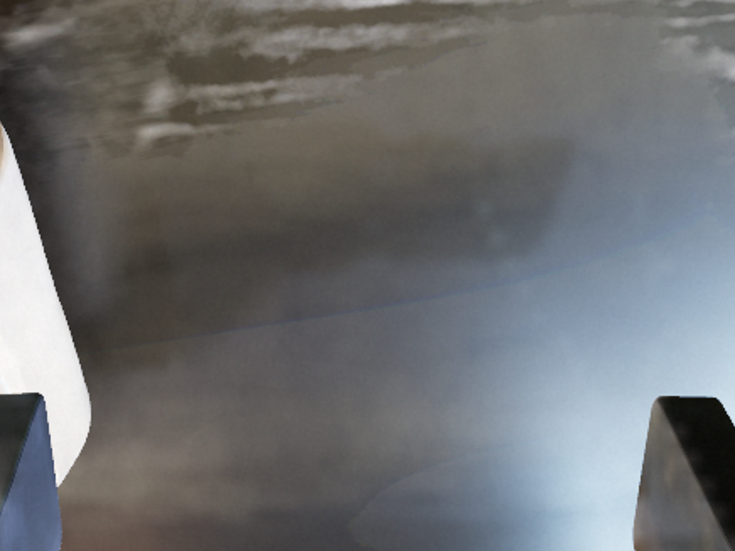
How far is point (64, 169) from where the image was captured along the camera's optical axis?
209 mm

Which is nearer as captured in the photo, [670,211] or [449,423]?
[670,211]

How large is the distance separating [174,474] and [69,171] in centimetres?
10.9

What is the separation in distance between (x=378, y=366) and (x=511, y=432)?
0.140ft

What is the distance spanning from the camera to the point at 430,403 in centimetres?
27.1

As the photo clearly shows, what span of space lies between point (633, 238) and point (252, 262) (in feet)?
0.249

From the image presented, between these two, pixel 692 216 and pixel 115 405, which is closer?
pixel 692 216

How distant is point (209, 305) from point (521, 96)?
82 mm

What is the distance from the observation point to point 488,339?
25.2 centimetres

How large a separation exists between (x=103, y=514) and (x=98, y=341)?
78 millimetres

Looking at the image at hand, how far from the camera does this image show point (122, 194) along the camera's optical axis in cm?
21.5

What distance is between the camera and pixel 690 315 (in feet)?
0.813

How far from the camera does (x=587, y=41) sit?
0.191 m

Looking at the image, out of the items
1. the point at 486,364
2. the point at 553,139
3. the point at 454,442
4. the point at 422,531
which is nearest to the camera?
the point at 553,139

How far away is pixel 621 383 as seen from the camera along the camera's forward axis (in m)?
0.266

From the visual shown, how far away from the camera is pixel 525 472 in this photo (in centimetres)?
29.5

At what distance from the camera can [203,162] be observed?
209 mm

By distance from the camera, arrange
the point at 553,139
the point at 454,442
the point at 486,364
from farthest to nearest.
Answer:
the point at 454,442
the point at 486,364
the point at 553,139

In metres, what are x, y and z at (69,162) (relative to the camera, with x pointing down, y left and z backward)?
(-0.021, 0.055, -0.208)

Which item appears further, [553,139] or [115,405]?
[115,405]

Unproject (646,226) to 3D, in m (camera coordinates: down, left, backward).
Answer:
(-0.010, -0.054, -0.226)

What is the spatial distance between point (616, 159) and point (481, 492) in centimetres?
12.1

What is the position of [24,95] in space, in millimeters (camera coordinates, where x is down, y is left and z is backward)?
(-32, 60, -196)
